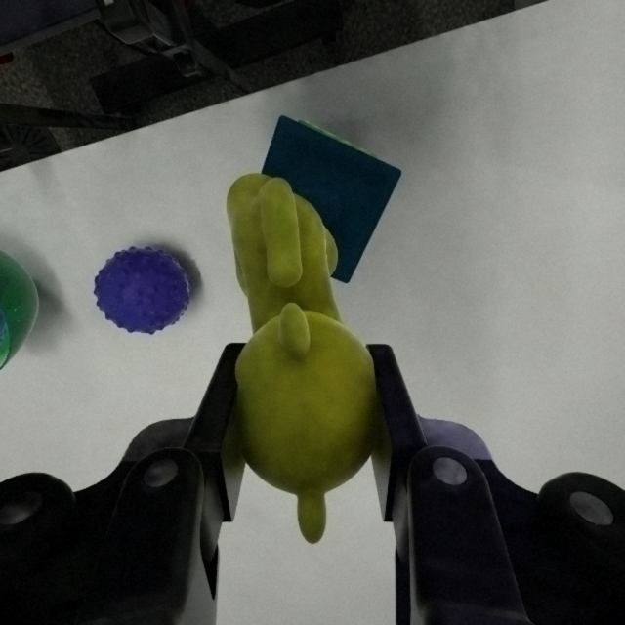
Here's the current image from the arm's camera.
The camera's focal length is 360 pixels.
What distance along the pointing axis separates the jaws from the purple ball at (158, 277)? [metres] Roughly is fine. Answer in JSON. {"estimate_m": 0.22}
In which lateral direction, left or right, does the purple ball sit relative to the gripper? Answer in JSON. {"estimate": "left"}
